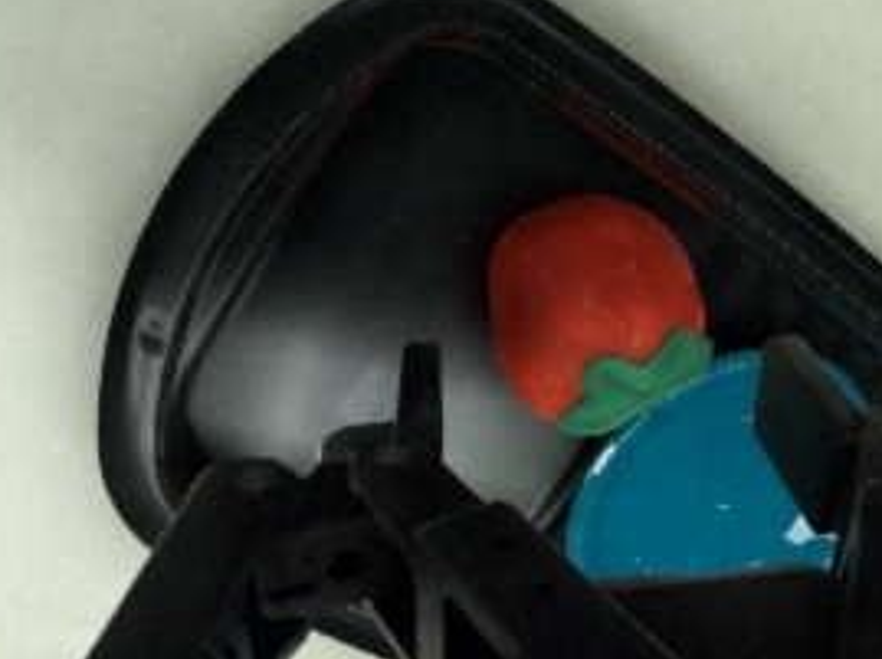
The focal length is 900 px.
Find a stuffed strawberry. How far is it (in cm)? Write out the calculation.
Pixel: (575, 345)
Endpoints: (556, 200), (629, 419)
Size in pixels = √((629 − 556)² + (419 − 200)²) = 231 px
True size ≈ 5.2 cm
Depth = focal length × true size ÷ size in pixels = 900 × 5.2 ÷ 231 = 20.3 cm
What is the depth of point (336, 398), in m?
0.223
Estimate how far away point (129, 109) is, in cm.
20.1
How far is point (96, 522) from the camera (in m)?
0.224
